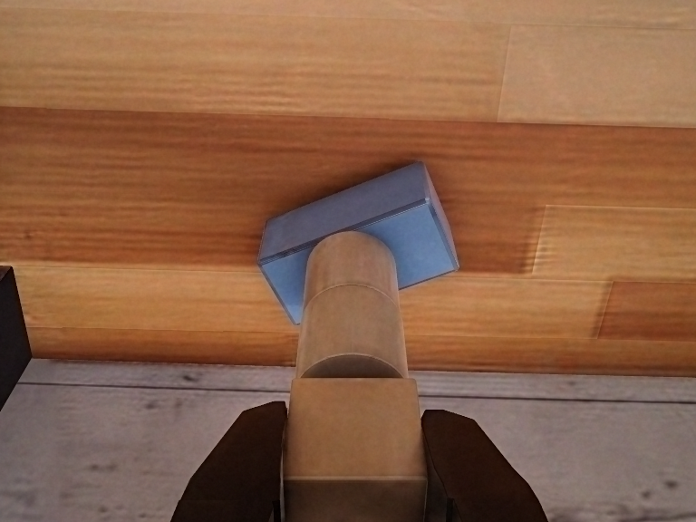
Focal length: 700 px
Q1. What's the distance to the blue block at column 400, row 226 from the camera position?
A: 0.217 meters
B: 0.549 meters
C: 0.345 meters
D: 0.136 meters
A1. A

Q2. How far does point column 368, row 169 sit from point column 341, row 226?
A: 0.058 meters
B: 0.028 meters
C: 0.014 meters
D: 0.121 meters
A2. B

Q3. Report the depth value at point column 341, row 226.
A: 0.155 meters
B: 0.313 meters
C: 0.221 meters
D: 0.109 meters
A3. C

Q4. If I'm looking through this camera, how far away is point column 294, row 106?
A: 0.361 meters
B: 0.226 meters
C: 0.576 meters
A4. B

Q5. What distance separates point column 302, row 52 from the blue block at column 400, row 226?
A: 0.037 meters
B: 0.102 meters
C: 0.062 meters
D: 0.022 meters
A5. C

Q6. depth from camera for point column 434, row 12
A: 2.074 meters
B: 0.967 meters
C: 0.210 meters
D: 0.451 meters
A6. C

